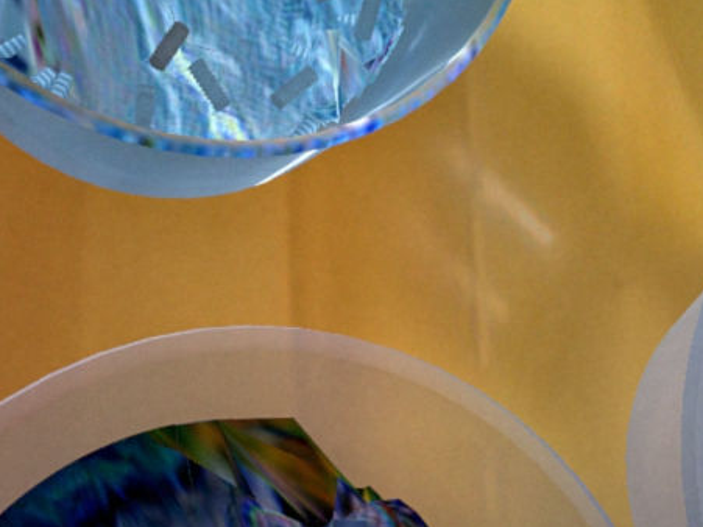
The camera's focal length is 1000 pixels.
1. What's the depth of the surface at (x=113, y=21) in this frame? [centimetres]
I'd say 21cm.
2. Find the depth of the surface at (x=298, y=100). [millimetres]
225mm.
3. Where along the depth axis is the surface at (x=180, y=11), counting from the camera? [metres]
0.22m.
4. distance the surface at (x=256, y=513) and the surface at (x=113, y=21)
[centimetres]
It's about 11cm.
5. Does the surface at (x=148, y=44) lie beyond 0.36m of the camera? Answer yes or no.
No
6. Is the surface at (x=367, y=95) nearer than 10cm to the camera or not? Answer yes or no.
No
